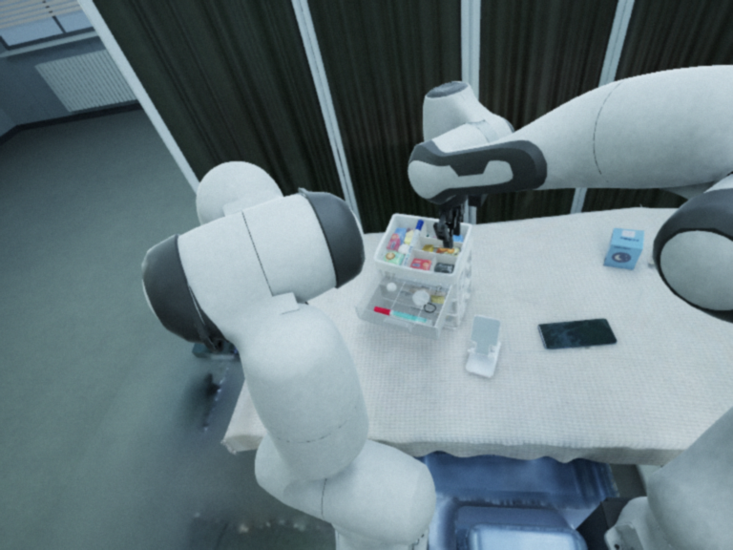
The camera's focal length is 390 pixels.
The white phone stand at <483, 340> lies at roughly 0.93 m from the camera.
The white organizer at <460, 286> lies at roughly 0.97 m from the camera.
The black smartphone at <588, 328> lies at roughly 0.96 m from the camera.
The blue box at <621, 245> lies at roughly 1.02 m from the camera.
